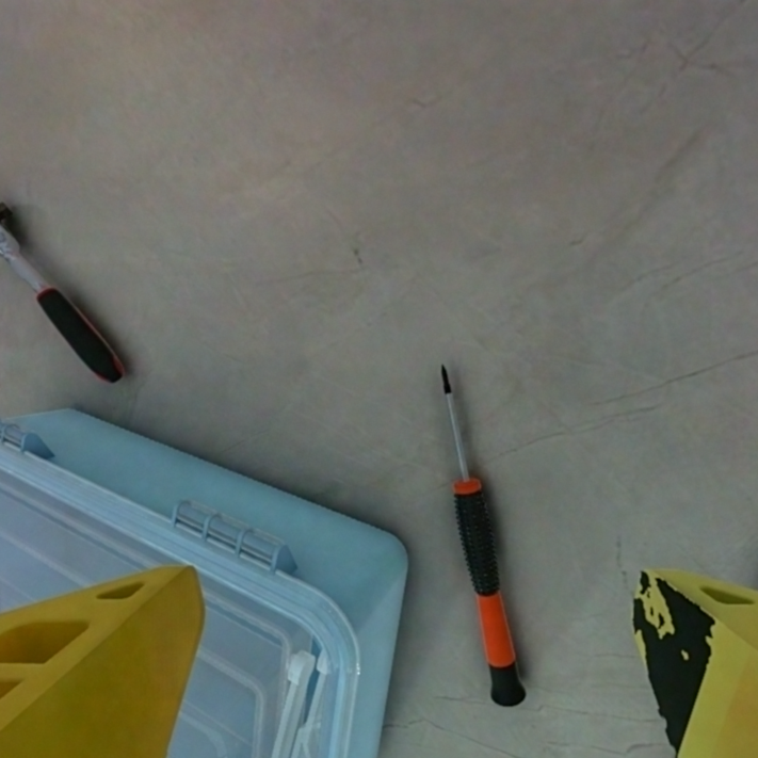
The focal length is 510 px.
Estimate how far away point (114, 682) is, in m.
0.068
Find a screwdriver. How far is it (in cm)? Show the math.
Position in the image: (499, 661)
Endpoints: (441, 369), (510, 706)
Span in the image = sqrt((510 - 441)^2 + (706 - 369)^2) = 344 px
Physical span: about 14.1 cm
Depth = focal length * physical span / span in the image = 510 * 14.1 / 344 = 20.9 cm
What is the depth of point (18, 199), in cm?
31.6
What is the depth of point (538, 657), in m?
0.213
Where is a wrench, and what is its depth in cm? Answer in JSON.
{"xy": [67, 318], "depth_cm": 28.8}
